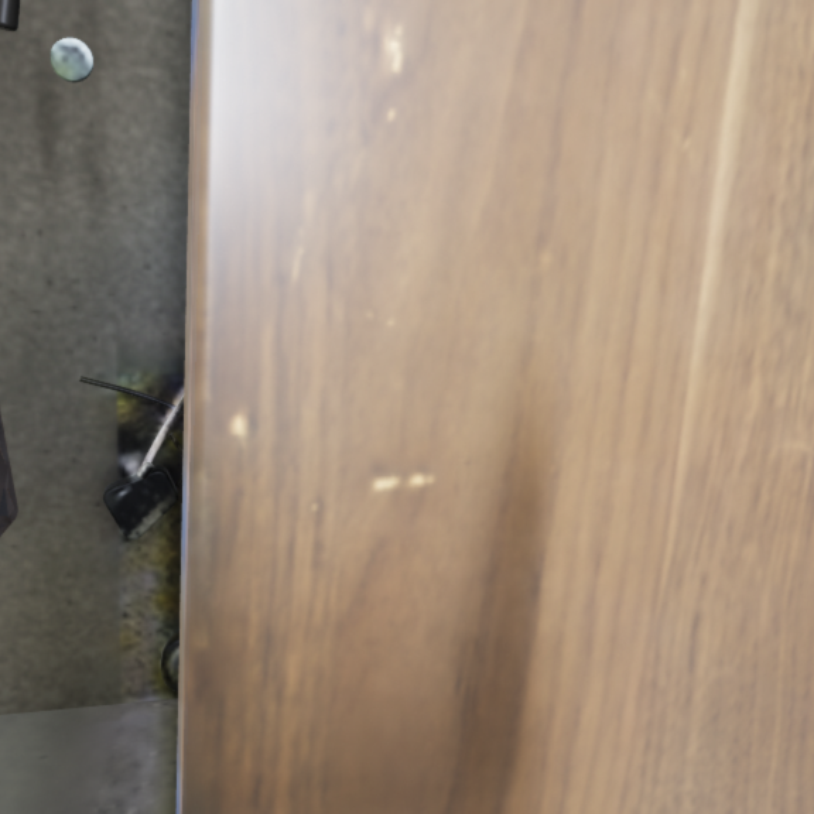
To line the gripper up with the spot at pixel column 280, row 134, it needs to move 2.8 centimetres left.
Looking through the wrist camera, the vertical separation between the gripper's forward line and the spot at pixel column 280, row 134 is 1.7 centimetres up.
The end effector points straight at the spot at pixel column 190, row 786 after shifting 5.1 centimetres left and 11.3 centimetres down.
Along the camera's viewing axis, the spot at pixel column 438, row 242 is 18.3 centimetres out.
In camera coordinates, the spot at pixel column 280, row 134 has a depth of 17.0 centimetres.
